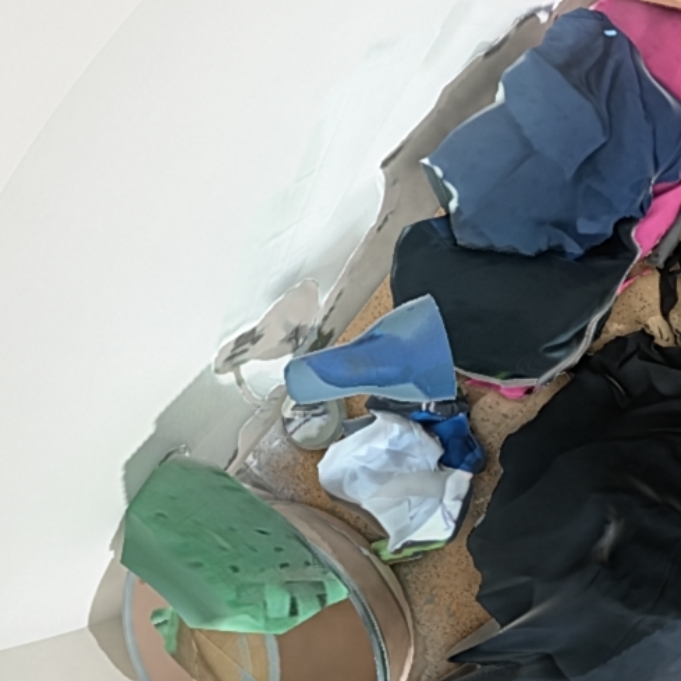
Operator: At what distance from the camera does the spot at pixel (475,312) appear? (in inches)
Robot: 25.1
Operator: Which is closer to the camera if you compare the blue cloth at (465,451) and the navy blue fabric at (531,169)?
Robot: navy blue fabric
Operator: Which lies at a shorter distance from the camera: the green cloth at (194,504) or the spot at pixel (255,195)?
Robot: spot at pixel (255,195)
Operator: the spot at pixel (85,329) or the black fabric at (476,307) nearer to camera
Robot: spot at pixel (85,329)
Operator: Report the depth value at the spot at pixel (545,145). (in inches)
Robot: 22.8
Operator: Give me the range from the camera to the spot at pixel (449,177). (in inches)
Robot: 24.5
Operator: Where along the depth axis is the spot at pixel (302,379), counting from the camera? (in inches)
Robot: 22.2
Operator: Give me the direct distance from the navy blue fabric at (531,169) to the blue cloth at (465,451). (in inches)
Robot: 15.2
